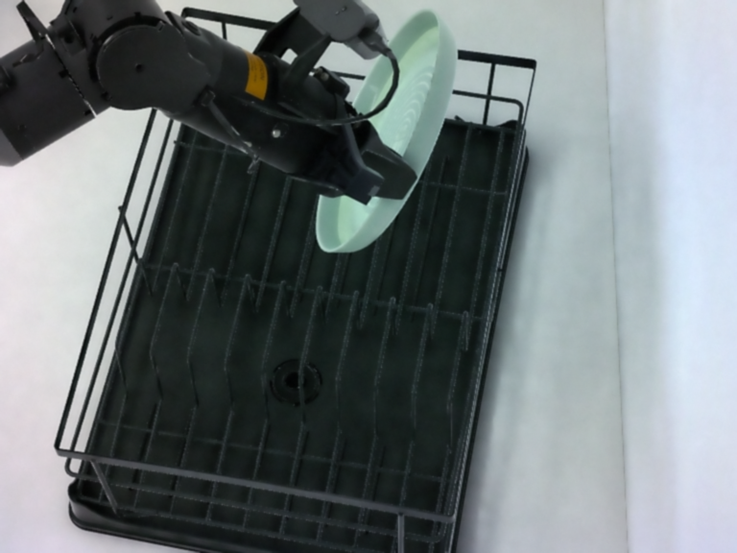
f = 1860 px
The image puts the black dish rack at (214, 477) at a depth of 132 cm.
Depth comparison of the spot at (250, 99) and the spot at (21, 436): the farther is the spot at (21, 436).
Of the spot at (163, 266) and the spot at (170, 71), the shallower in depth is the spot at (170, 71).
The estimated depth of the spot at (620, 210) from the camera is 151 cm.
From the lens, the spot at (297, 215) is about 155 cm away.
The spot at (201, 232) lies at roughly 154 cm from the camera.
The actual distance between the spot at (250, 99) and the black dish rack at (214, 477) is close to 33 cm.
